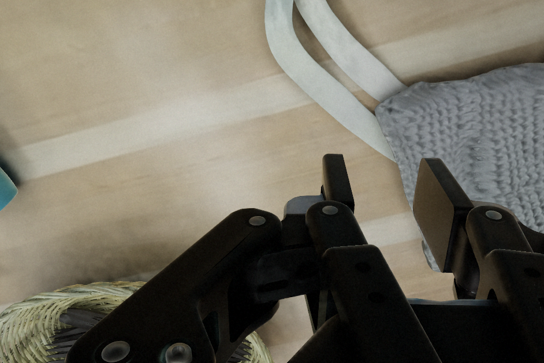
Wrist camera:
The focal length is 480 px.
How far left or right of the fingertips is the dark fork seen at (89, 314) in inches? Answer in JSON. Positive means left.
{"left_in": 8.1}
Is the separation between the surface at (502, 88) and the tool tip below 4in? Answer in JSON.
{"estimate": false}
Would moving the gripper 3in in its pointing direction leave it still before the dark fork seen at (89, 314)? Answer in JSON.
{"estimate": true}
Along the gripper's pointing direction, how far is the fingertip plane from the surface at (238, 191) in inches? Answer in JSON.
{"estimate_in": 7.3}
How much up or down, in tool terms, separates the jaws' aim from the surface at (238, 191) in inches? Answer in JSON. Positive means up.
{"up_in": -4.0}
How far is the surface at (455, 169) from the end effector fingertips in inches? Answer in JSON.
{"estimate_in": 7.7}
